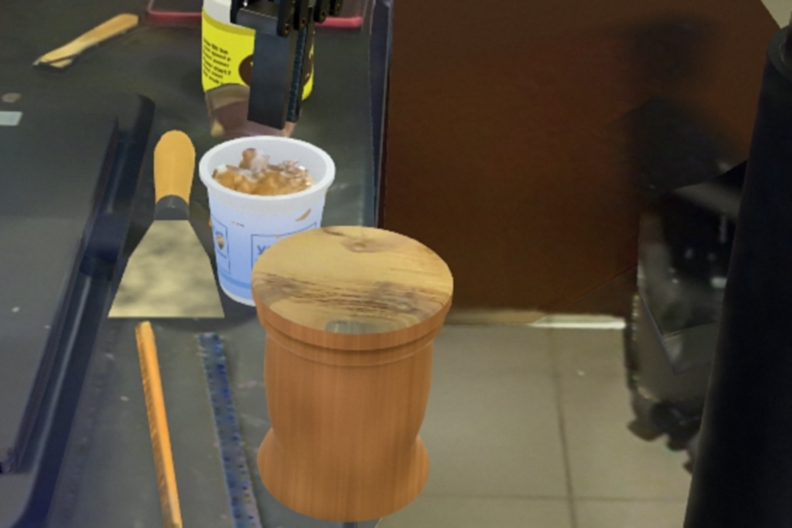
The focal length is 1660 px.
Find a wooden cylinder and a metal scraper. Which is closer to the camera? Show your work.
Wooden cylinder: at (355, 415), depth ≈ 74.4 cm
Metal scraper: at (161, 291), depth ≈ 93.3 cm
Depths: 74.4 < 93.3
Answer: wooden cylinder
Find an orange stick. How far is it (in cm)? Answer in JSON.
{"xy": [165, 477], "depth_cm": 78.2}
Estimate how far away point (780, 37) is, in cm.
102.4
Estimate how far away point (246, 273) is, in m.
0.917
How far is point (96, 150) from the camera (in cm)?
103.5
